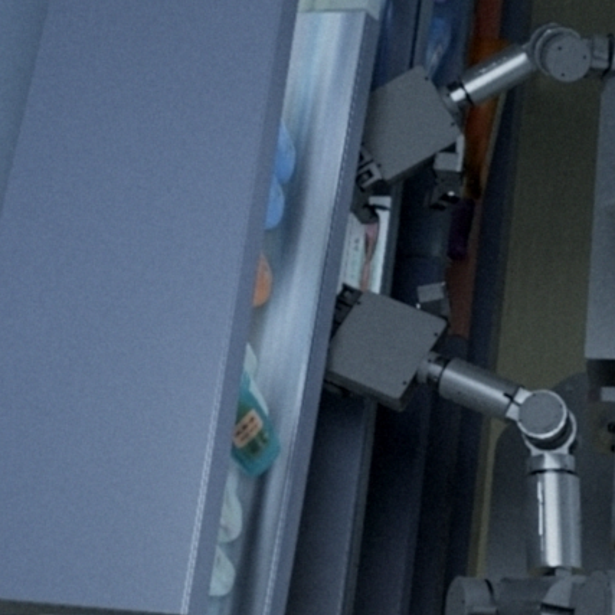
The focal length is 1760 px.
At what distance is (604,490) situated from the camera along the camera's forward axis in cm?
292.3

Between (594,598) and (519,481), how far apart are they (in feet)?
3.819

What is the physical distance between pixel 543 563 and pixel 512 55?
2.325 feet

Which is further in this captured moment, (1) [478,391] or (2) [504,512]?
(2) [504,512]

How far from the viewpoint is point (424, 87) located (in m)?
2.400

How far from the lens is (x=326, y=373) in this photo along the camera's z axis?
2199 mm

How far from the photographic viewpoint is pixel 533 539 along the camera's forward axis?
2.083 metres

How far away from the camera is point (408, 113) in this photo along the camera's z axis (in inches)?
94.34

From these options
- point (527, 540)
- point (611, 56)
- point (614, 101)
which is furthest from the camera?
point (611, 56)

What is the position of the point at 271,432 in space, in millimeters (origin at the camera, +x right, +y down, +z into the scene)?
(-41, 143, 2007)

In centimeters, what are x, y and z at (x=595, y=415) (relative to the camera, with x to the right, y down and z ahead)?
(30.6, 11.5, 188.4)

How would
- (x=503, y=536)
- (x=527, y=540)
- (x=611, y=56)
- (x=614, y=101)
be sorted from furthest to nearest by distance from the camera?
(x=503, y=536) > (x=611, y=56) > (x=527, y=540) > (x=614, y=101)

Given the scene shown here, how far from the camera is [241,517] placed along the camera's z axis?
6.661 feet

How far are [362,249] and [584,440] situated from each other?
64.2 centimetres

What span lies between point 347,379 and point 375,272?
1.262 feet

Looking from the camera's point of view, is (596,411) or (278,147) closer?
(596,411)

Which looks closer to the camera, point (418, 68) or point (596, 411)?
point (596, 411)

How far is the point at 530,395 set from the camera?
2.115 meters

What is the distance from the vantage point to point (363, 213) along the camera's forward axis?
96.94 inches

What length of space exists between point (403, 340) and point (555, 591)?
439 mm

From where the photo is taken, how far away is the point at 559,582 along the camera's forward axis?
6.112 feet

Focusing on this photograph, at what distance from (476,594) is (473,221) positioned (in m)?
1.370

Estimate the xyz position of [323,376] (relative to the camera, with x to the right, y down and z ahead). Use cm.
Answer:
(2.0, 8.7, 221.2)
